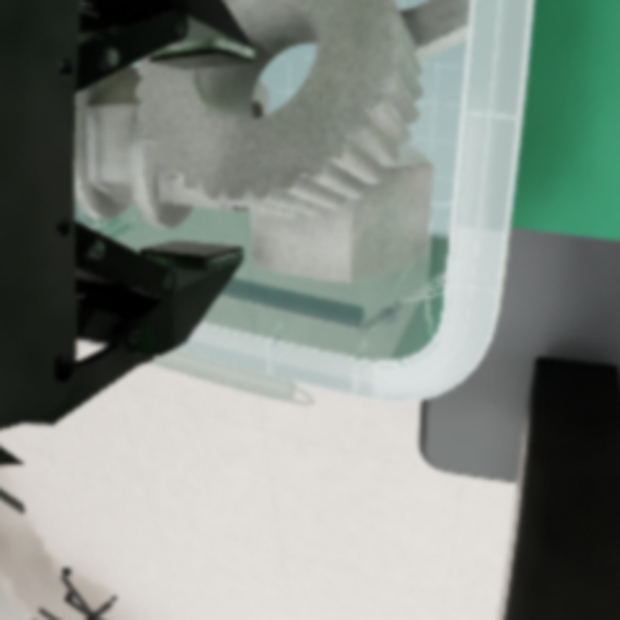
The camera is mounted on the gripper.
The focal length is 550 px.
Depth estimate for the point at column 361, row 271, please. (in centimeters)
approximately 24.5 centimeters
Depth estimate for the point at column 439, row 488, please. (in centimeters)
approximately 149.8 centimeters
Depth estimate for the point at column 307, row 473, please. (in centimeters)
approximately 167.4 centimeters
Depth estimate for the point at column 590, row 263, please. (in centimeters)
approximately 81.9 centimeters
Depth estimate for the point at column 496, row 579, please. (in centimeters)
approximately 159.0 centimeters
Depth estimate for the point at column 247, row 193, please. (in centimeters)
approximately 18.5 centimeters
